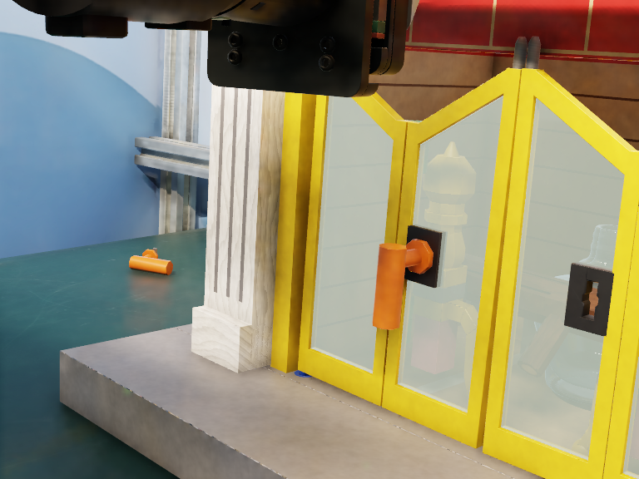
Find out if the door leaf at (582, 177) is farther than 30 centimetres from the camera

yep

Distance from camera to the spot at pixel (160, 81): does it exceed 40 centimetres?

yep

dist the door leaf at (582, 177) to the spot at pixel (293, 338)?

approx. 19.0 centimetres

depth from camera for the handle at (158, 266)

approx. 78.0 centimetres

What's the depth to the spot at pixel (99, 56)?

approx. 92.6 centimetres

